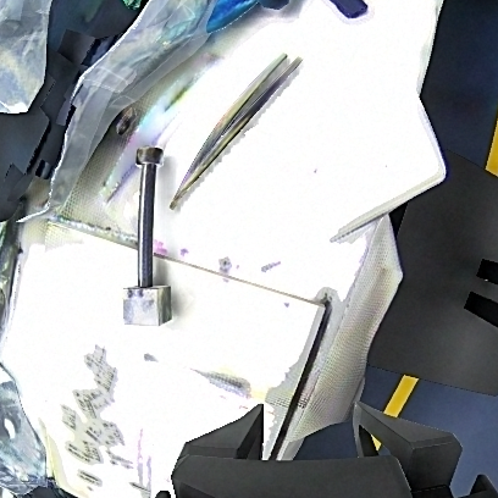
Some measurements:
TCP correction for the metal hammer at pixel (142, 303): left 0.106 m, up 0.050 m
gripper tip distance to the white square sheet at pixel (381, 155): 0.175 m
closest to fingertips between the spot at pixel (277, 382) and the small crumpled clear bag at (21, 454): the spot at pixel (277, 382)
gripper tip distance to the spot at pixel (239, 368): 0.083 m
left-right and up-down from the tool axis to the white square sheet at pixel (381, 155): right 0.055 m, up 0.148 m
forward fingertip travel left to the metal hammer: 0.042 m
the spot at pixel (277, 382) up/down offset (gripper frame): down 0.019 m
